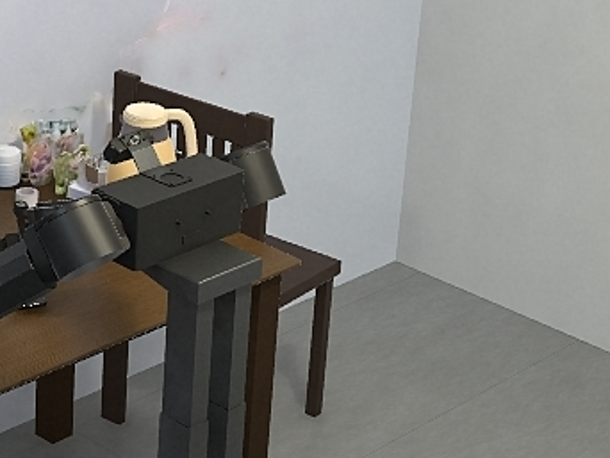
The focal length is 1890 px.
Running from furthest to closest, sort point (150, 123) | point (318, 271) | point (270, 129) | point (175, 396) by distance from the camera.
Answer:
point (318, 271)
point (270, 129)
point (150, 123)
point (175, 396)

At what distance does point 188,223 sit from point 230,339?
220mm

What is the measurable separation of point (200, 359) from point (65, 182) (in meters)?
1.348

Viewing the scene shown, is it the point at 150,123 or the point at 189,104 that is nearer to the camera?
the point at 150,123

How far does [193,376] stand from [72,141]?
153.6 centimetres

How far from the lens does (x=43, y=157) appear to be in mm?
4482

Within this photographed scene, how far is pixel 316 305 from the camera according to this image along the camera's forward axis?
16.251 ft

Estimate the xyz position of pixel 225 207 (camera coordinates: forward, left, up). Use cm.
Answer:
(327.2, 13.8, 3.7)

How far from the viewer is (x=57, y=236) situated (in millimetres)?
3054

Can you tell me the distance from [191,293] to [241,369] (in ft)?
0.763

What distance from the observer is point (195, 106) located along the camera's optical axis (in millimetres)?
4491

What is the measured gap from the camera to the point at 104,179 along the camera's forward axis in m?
4.395

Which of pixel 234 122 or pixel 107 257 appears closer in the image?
pixel 107 257

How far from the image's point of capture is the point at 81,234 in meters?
3.050

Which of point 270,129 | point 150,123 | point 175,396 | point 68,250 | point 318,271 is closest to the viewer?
point 68,250

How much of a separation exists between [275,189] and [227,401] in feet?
1.258

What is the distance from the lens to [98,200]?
3103 mm

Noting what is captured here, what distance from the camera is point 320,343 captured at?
498.5 centimetres

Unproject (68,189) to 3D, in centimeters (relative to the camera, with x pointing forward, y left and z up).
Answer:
(444.3, 55.7, 9.2)

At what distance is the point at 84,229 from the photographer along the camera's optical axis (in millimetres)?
3053

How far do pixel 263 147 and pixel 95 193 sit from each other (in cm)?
35.0

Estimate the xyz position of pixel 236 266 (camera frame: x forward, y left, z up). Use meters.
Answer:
(3.195, 0.116, -0.063)
